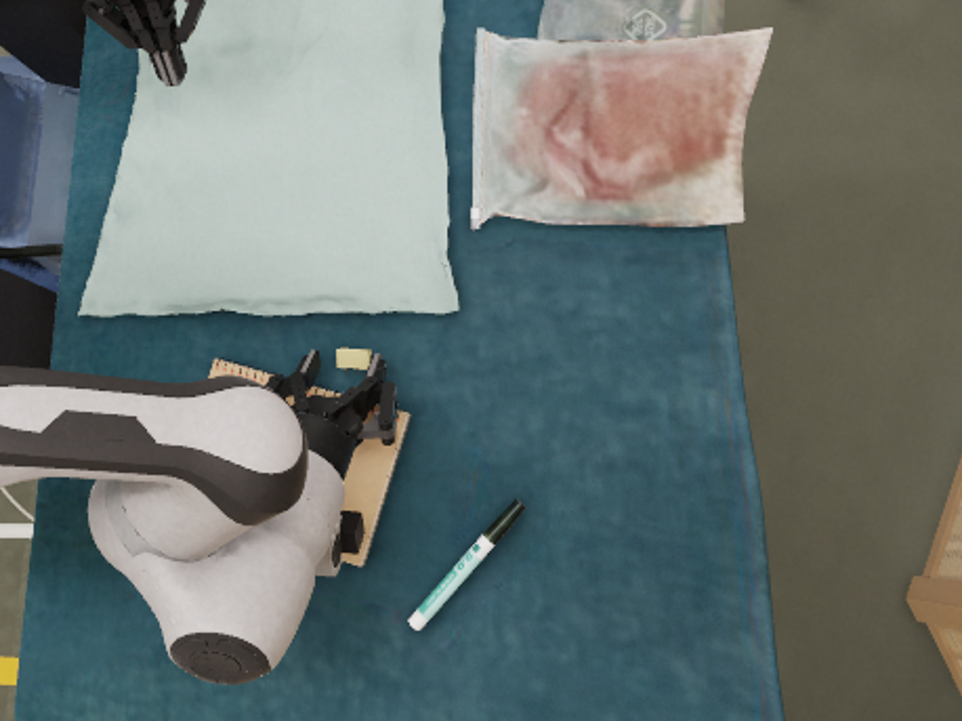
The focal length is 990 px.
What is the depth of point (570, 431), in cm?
90.9
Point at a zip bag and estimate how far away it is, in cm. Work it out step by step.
Pixel: (656, 122)
Opposite edges: (473, 129), (743, 129)
Apparent size = 743 − 473 = 270 px
Physical size ≈ 24.7 cm
Depth = focal length × physical size / apparent size = 990 × 24.7 / 270 = 90.6 cm
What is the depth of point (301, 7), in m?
1.10
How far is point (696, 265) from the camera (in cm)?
92.1
